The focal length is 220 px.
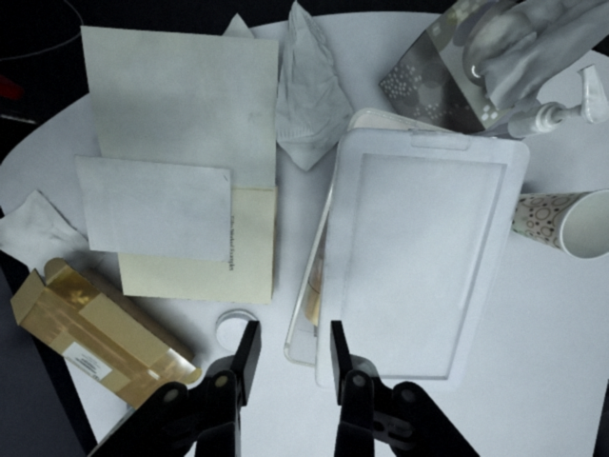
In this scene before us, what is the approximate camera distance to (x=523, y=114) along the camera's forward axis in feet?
0.716

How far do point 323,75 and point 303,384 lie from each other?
0.551 meters

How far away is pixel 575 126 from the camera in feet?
1.118

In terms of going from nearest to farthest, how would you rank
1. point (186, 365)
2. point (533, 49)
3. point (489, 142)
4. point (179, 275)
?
point (533, 49), point (489, 142), point (179, 275), point (186, 365)

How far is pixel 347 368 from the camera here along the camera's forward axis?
10.2 cm

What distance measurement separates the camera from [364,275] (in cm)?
26.0

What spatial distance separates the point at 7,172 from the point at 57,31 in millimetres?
1078

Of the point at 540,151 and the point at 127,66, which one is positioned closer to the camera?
the point at 127,66

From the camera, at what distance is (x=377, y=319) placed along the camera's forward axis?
275 mm

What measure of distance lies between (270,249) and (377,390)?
25.4 centimetres

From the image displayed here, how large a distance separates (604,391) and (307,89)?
0.850 meters

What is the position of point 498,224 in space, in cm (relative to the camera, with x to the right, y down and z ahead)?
(21.9, -0.5, 24.5)

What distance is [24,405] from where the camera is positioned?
1.074 metres

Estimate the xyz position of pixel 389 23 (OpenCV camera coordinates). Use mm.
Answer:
(120, -290, 306)

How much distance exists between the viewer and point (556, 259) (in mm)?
392

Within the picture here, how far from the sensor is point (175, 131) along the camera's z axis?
287mm

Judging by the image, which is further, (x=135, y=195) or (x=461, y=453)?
(x=135, y=195)
